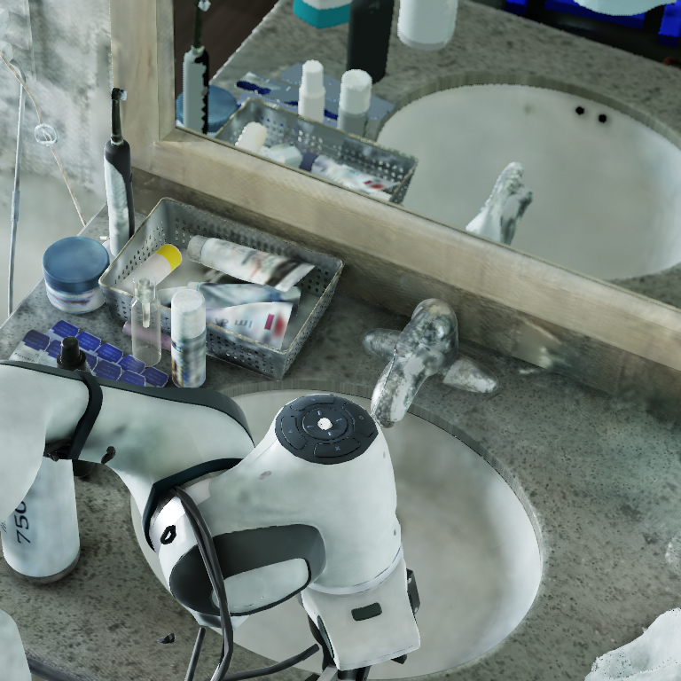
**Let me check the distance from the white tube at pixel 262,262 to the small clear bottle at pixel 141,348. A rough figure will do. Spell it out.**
Seventeen centimetres.

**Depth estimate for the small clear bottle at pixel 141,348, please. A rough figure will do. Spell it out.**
One hundred eighty-one centimetres.

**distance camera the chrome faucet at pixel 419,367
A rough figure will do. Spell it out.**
One hundred seventy-six centimetres.

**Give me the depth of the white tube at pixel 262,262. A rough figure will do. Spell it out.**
One hundred eighty-eight centimetres.

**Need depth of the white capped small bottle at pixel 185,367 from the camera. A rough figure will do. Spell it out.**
One hundred seventy-nine centimetres.

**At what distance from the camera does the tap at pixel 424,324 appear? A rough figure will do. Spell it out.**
One hundred seventy-four centimetres.

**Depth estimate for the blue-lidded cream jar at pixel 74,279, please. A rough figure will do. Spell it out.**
One hundred eighty-four centimetres.

